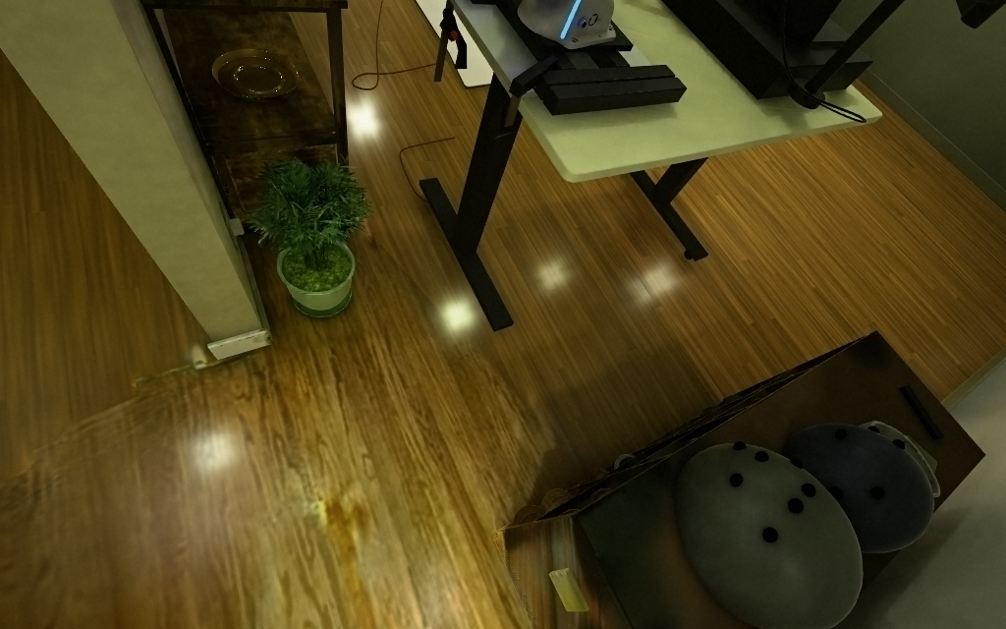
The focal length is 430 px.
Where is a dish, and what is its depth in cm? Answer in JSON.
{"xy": [231, 75], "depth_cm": 112.7}
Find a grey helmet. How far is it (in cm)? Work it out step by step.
Location: (729, 534)
Endpoints: (707, 588), (826, 489)
Span in pixels = √((826 − 707)² + (588 − 489)²) = 155 px
Real span ≈ 23.8 cm
Distance = focal length × real span ÷ span in pixels = 430 × 23.8 ÷ 155 = 66.0 cm
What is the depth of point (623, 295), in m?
1.697
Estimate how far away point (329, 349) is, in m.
1.282
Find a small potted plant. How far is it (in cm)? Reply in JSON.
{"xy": [315, 284], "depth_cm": 119.2}
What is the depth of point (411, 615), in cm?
102.6
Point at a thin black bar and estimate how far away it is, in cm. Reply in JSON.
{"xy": [916, 401], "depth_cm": 100.9}
